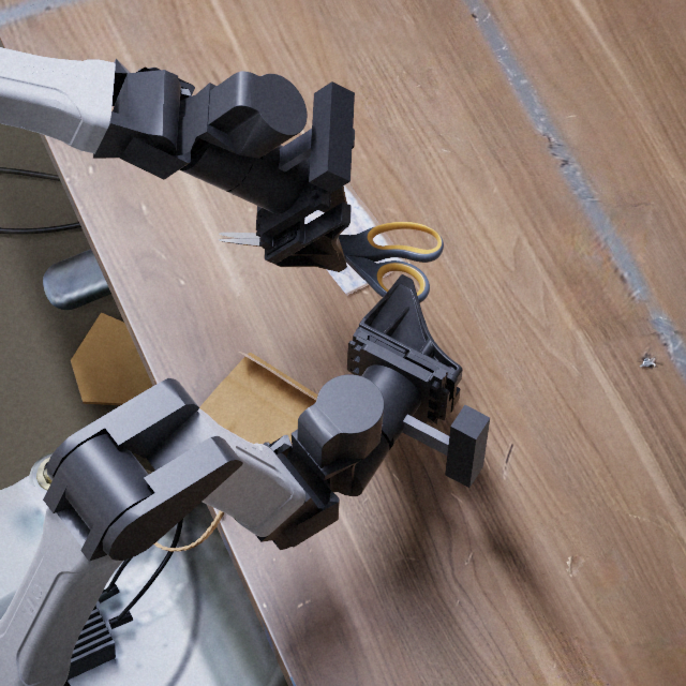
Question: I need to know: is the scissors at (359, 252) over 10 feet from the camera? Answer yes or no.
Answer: No.

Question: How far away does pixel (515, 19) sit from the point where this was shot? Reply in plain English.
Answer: About 9.1 feet from the camera.

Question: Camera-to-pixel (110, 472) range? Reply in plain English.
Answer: Roughly 6.9 feet from the viewpoint.

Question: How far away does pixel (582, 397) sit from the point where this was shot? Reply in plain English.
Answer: Roughly 8.4 feet from the viewpoint.

